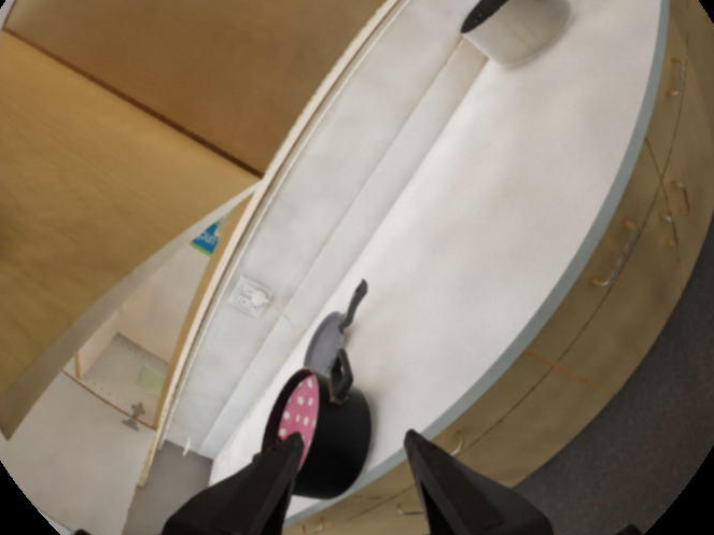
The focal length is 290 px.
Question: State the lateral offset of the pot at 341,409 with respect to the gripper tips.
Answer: 1.7 cm to the left

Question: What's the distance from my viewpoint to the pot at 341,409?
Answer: 38.1 cm

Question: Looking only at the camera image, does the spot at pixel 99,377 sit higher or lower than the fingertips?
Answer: higher

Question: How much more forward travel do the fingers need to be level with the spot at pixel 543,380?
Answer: 24.0 cm

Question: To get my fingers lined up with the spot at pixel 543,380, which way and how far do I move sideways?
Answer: 32.1 cm to the right

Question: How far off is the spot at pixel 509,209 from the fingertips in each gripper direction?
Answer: 23.6 cm to the right, 10.9 cm up and 28.6 cm forward

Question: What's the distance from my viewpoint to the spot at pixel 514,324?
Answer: 28.6 cm

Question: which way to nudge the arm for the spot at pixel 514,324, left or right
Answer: right

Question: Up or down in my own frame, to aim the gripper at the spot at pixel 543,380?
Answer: down

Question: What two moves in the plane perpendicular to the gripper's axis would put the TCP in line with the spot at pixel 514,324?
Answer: 18.6 cm to the right and 2.4 cm down

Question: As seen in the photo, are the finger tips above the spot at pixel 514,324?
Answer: no

